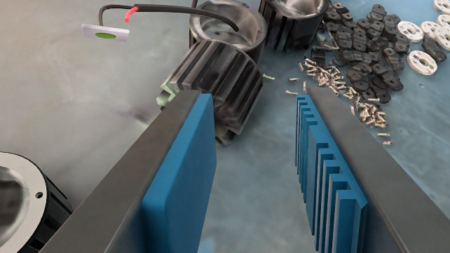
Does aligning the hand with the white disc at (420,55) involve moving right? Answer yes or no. yes
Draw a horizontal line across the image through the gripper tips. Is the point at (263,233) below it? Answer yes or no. Yes.
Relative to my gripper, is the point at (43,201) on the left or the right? For the point at (43,201), it's left.
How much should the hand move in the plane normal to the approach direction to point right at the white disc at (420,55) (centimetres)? The gripper should go 14.4 centimetres right and 1.5 centimetres down.
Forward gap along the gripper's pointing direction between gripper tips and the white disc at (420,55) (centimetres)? About 19.1 centimetres along the axis.
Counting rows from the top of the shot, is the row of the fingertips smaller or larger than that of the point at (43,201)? The row number is smaller for the fingertips.
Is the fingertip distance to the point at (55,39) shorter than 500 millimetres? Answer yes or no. yes
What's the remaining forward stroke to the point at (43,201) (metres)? Close to 0.026 metres.
